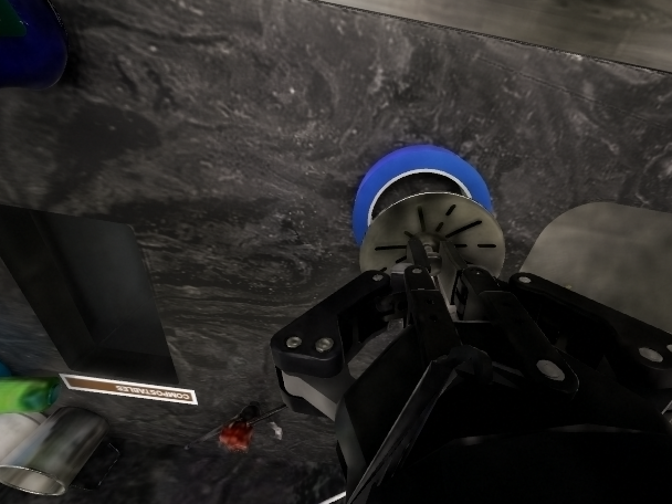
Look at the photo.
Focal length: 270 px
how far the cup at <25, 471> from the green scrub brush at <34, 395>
16.9 centimeters.
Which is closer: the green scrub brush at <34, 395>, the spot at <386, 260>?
The spot at <386, 260>.
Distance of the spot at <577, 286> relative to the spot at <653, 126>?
32.3 centimeters.
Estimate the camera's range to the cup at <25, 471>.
43.6 centimeters.
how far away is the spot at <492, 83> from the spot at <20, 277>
48.9 centimeters.
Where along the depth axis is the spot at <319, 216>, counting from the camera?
24.1 centimeters.
